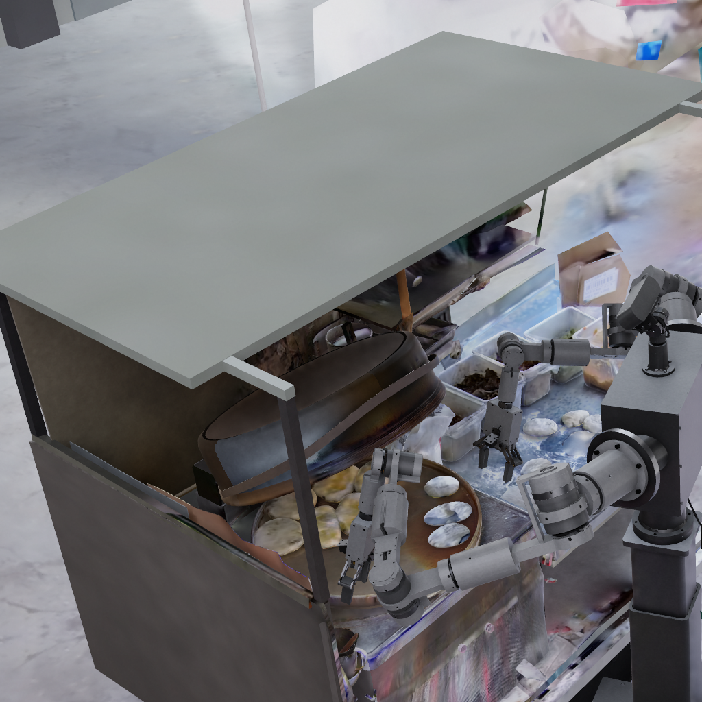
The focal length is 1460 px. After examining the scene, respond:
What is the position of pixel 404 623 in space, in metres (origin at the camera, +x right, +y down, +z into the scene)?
(0.108, 0.546, 2.934)

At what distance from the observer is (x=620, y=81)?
3914 mm

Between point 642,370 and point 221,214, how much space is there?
1.078 meters

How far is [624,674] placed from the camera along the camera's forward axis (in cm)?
447.7

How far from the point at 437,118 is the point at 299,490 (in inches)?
52.73

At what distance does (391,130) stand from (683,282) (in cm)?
87.8

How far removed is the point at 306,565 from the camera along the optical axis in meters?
3.602

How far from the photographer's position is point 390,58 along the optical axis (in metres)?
4.305

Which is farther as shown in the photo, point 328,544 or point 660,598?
point 328,544

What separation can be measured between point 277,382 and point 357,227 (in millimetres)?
659

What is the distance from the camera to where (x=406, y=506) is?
299.4cm

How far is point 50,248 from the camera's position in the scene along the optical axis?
3469 mm

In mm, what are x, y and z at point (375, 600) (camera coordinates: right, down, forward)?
(57, 588, 3456)

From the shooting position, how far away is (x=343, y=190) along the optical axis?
3.538 meters

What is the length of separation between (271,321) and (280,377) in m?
0.783

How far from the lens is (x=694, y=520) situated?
331.1cm

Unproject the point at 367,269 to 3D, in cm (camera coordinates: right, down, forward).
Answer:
(3.5, -17.5, 316.2)

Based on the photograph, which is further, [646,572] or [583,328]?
[583,328]

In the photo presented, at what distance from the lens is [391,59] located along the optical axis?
4298 mm

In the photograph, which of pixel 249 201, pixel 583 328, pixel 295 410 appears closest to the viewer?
pixel 295 410

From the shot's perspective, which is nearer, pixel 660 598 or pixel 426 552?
pixel 660 598

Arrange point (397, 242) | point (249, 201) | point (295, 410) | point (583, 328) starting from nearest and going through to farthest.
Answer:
point (295, 410), point (397, 242), point (249, 201), point (583, 328)

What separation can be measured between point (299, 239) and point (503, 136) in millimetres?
679
